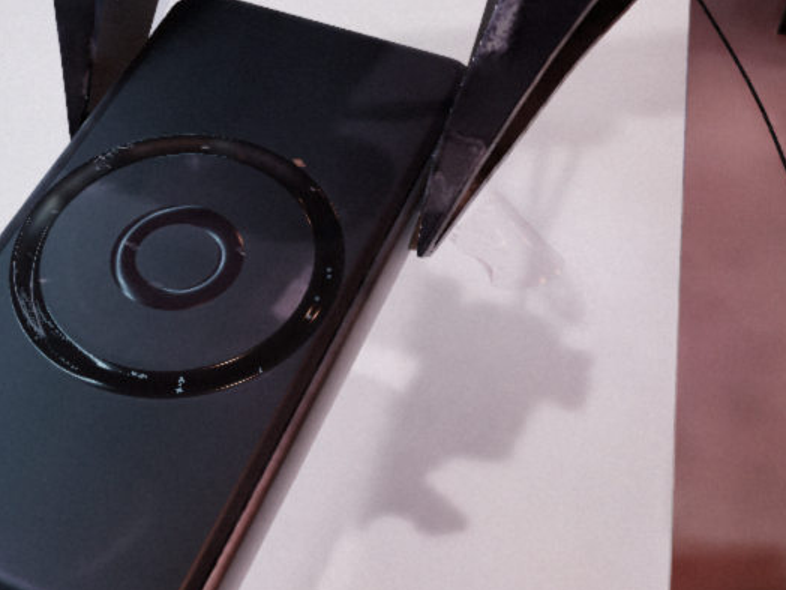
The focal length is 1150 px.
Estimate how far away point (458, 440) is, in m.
0.33
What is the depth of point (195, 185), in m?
0.22
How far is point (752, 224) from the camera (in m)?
1.36
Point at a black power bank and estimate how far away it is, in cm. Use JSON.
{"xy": [56, 416], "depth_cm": 19.3}
